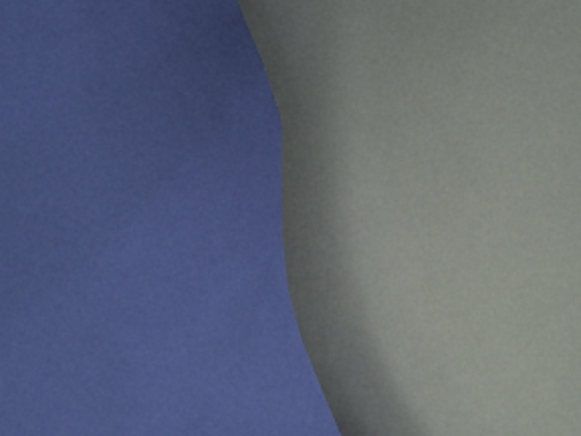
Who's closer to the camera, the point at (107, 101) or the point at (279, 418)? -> I'd say the point at (107, 101).
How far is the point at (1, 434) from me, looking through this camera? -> Roughly 14.3 cm from the viewpoint.
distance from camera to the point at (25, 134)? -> The camera is 12.4 cm from the point at (25, 134).
